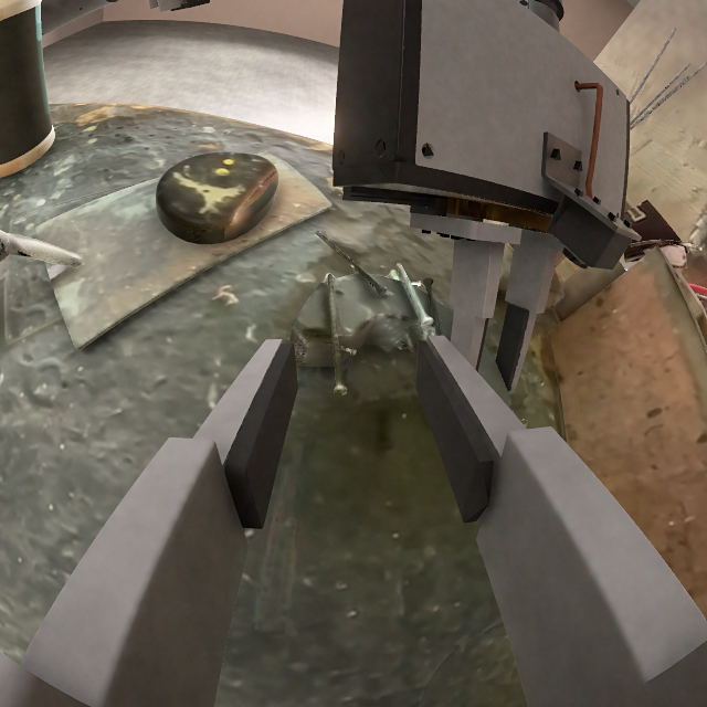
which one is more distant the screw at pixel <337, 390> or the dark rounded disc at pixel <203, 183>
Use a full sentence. As for the screw at pixel <337, 390> and the dark rounded disc at pixel <203, 183>, the farther away is the dark rounded disc.
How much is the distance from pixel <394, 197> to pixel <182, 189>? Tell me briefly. Pixel <394, 197> and pixel <182, 189> are 0.125 m apart.
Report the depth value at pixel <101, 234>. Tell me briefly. In camera coordinates, pixel <101, 234> has a depth of 0.150 m.
